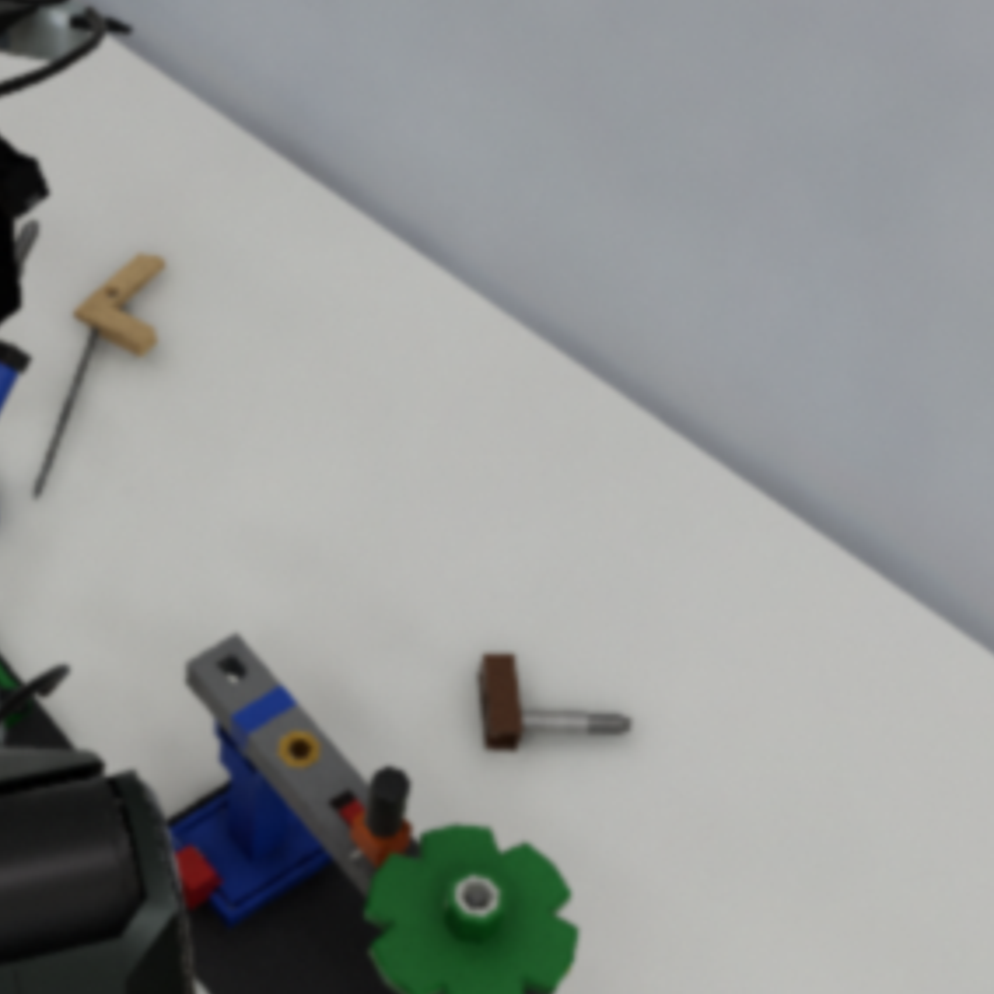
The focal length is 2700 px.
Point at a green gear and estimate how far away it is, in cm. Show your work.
Pixel: (523, 929)
Edges: (375, 924), (573, 924)
Size in pixels = 573 - 375 = 198 px
Actual size ≈ 8.1 cm
Distance = focal length · actual size / size in pixels = 2700 · 8.1 / 198 = 110.5 cm
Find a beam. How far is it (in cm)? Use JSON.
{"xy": [292, 761], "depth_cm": 117.4}
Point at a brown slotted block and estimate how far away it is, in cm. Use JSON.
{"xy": [502, 705], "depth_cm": 132.3}
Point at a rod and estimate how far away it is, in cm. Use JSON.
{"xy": [138, 274], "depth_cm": 149.9}
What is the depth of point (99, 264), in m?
1.515
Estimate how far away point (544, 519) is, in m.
1.413
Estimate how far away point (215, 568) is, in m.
1.394
